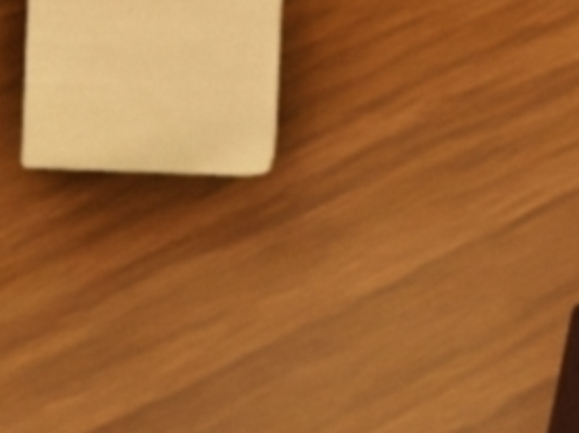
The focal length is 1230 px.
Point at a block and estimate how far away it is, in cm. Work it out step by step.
Pixel: (105, 36)
Edges: (27, 43), (278, 53)
Apparent span = √((278 − 27)² + (53 − 43)²) = 251 px
Physical span ≈ 2.9 cm
Distance = focal length × physical span ÷ apparent span = 1230 × 2.9 ÷ 251 = 14.2 cm
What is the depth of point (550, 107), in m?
0.160
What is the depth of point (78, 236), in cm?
15.9
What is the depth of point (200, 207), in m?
0.159
